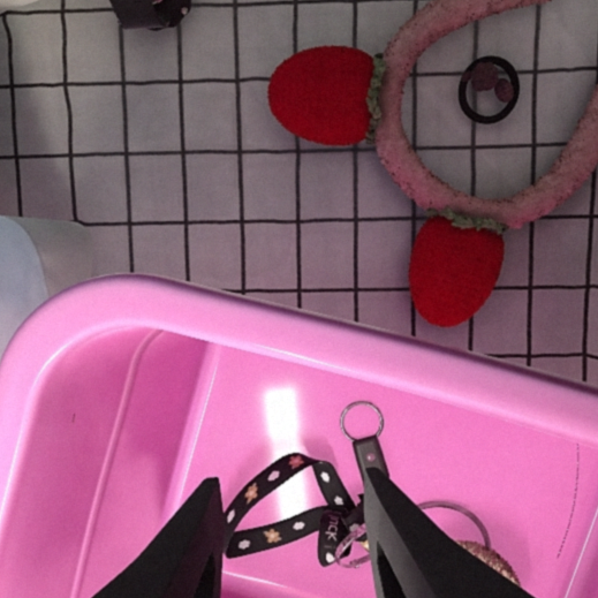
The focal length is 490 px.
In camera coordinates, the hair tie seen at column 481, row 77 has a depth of 11.8 inches.
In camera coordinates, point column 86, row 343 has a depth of 6.3 inches.
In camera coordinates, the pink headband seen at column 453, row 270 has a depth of 11.5 inches.
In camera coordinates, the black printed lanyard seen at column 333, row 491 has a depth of 13.5 inches.
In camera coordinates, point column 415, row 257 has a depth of 12.0 inches.
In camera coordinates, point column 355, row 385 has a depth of 13.3 inches.
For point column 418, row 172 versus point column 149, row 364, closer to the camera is point column 149, row 364.
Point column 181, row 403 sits 12.2 inches from the camera.
